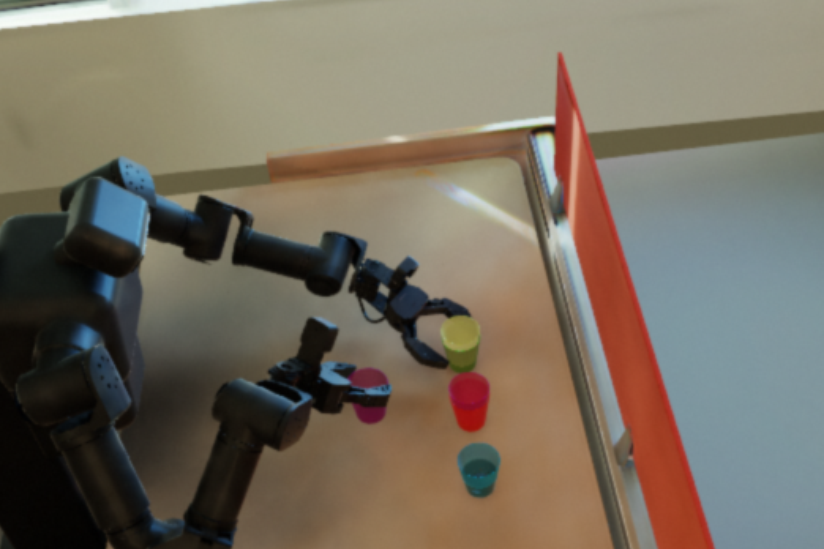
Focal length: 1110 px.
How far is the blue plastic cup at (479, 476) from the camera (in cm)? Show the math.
True size: about 9.8 cm
Edge pixels: (479, 443), (479, 498)
Apparent size = 498 - 443 = 55 px
Distance from the camera = focal length * true size / apparent size = 1110 * 9.8 / 55 = 197.8 cm
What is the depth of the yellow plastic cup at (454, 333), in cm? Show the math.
True size: about 7.7 cm
Edge pixels: (440, 333), (479, 333)
Apparent size = 479 - 440 = 39 px
Distance from the camera = focal length * true size / apparent size = 1110 * 7.7 / 39 = 219.2 cm
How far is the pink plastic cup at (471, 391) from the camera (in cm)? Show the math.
True size: about 7.3 cm
Edge pixels: (450, 391), (488, 391)
Apparent size = 488 - 450 = 38 px
Distance from the camera = focal length * true size / apparent size = 1110 * 7.3 / 38 = 213.2 cm
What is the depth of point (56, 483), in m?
2.097
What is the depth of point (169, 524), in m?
1.722
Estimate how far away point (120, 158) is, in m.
1.960
